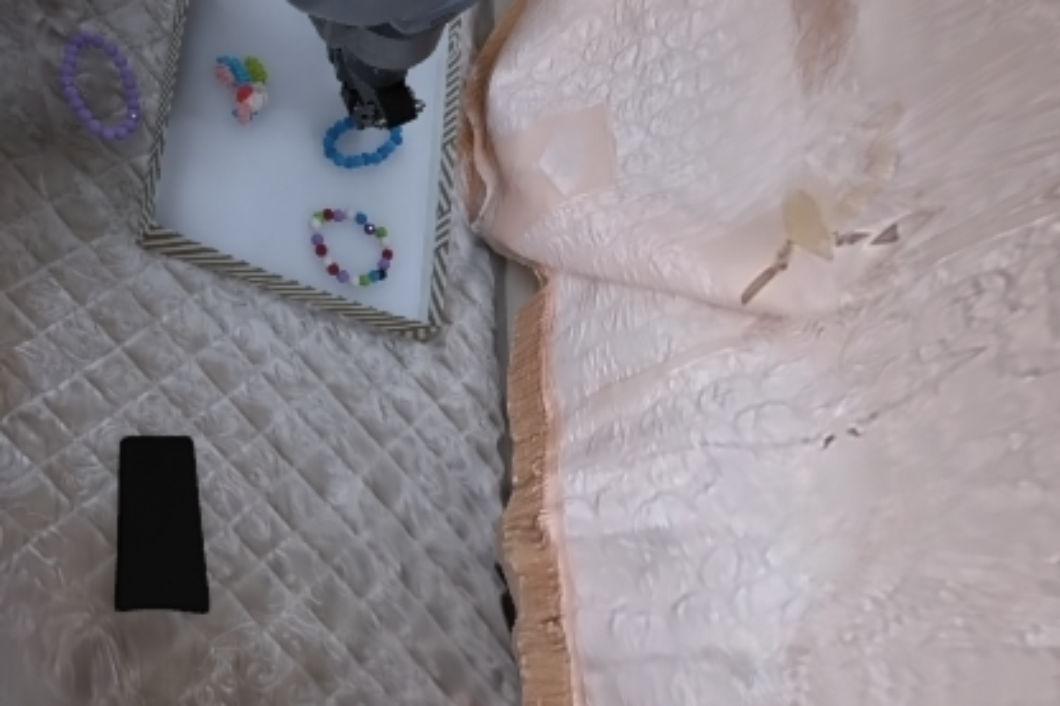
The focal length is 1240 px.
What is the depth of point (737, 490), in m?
0.86
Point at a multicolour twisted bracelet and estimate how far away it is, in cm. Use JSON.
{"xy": [225, 67], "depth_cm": 95.6}
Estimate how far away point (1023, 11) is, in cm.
78.6
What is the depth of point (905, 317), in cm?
80.0
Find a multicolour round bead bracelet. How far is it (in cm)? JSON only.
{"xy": [340, 273], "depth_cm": 97.1}
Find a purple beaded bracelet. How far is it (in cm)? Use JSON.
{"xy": [75, 103], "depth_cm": 86.8}
